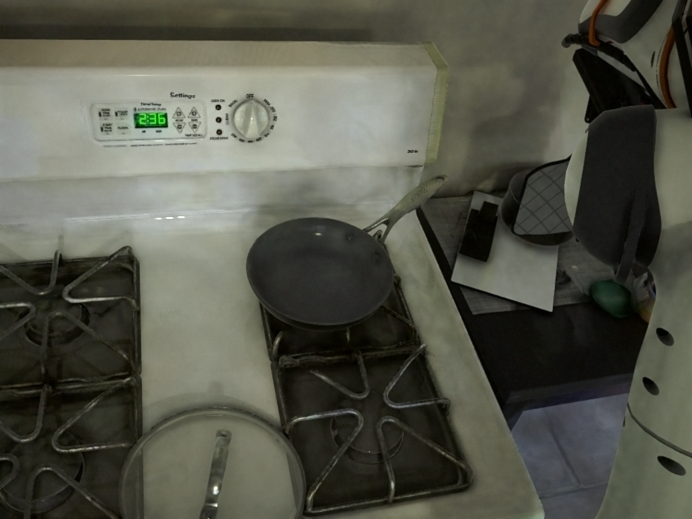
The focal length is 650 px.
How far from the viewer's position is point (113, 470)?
781 millimetres

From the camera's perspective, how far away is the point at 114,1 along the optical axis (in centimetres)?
100.3

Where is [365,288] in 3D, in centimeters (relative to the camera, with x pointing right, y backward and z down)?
(2.9, -95.9, 4.2)

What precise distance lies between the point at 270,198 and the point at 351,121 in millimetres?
198

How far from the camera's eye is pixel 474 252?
130.9 centimetres

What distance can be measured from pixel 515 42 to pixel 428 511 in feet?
2.831

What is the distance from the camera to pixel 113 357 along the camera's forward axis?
89.0 centimetres

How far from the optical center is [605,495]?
0.412 metres

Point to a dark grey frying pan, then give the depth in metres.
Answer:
(328, 272), 0.972 metres

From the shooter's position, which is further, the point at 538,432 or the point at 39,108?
the point at 538,432

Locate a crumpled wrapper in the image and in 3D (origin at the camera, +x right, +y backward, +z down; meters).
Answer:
(639, 295), at (0.565, -1.258, 0.070)

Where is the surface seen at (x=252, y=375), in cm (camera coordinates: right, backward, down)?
(-12.5, -87.6, 15.5)

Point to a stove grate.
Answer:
(390,498)

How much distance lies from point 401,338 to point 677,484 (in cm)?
63.5

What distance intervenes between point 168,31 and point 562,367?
34.79 inches

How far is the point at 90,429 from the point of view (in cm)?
81.3

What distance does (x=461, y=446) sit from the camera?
845 mm

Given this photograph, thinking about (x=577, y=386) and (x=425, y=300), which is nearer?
(x=425, y=300)

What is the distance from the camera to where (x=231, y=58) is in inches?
35.65

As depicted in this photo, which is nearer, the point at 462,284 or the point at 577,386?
the point at 577,386
